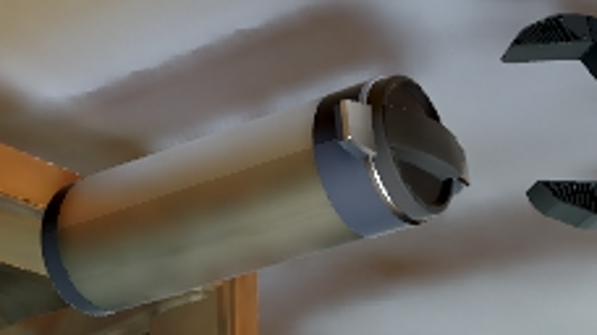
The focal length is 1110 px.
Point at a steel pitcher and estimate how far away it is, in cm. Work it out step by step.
Position in the image: (161, 202)
Edge pixels: (204, 136), (244, 274)
Size in the image = sqrt((244 - 204)**2 + (274 - 136)**2) = 144 px
Real size ~ 10.2 cm
Distance = focal length * real size / size in the image = 1110 * 10.2 / 144 = 78.6 cm
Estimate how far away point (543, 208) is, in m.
0.72
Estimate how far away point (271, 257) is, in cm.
77.3
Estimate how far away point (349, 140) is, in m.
0.69
